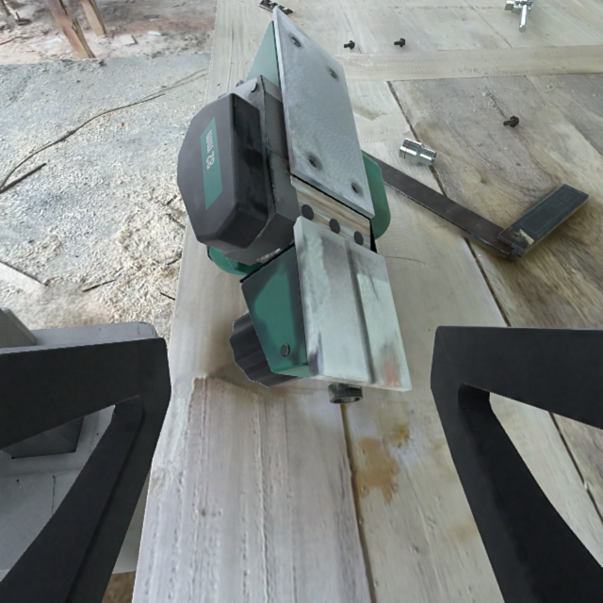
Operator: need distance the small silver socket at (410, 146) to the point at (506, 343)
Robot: 44.9 cm
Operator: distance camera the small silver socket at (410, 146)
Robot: 45.6 cm
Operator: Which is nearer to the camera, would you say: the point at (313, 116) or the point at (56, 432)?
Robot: The point at (313, 116)
